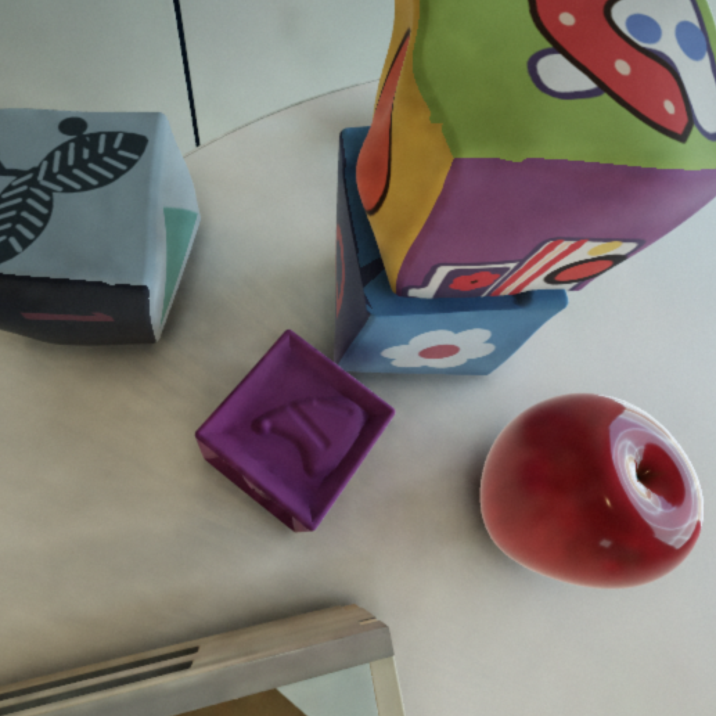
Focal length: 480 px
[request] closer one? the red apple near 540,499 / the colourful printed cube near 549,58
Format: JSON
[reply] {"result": "colourful printed cube"}
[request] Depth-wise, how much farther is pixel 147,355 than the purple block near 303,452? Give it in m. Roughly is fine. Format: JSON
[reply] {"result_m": 0.05}
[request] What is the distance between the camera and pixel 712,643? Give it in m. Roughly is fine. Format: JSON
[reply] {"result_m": 0.24}
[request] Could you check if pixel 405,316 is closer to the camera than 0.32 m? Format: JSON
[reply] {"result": true}
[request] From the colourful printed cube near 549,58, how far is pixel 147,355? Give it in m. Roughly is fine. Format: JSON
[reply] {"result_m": 0.20}
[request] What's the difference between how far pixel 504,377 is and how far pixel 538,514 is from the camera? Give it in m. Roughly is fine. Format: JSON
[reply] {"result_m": 0.08}
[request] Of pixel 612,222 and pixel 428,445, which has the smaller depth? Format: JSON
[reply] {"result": "pixel 612,222"}
